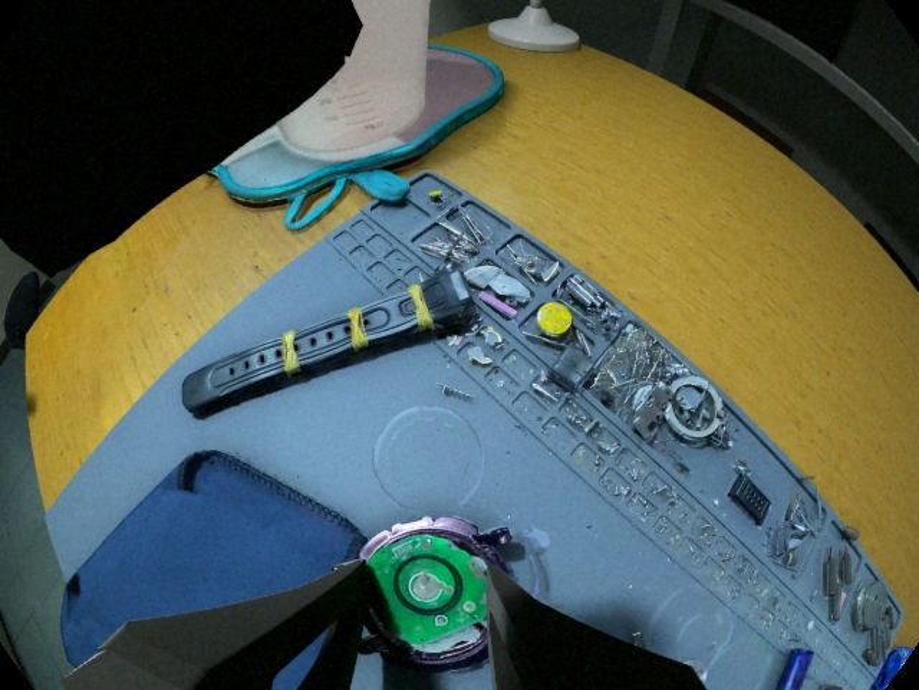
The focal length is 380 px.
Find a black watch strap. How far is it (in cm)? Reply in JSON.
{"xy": [411, 311], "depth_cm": 14.6}
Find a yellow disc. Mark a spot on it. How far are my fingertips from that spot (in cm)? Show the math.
Where the fingertips would meet: pixel (425, 581), depth ≈ 9.7 cm
Yellow disc: pixel (554, 318), depth ≈ 14.5 cm
Ahead = object depth - fingertip depth = 14.5 - 9.7 = 4.8 cm
Right of the fingertips ≈ 4.8 cm
Down from the fingertips ≈ -8.1 cm
Straight-line distance = √(ahead² + right² + down²) = √(4.8² + 4.8² + (-8.1)²) = 10.6 cm
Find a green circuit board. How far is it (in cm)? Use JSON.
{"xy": [401, 581], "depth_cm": 9.7}
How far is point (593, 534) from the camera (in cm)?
11.8
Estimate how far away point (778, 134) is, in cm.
61.3
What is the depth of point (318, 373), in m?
0.147
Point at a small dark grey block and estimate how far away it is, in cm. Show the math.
Pixel: (573, 371)
Edges: (559, 357), (587, 379)
Span in pixels = √((587 - 559)² + (379 - 357)²) = 36 px
True span ≈ 1.4 cm
Distance from the camera = focal length × true span / span in pixels = 380 × 1.4 / 36 = 14.8 cm
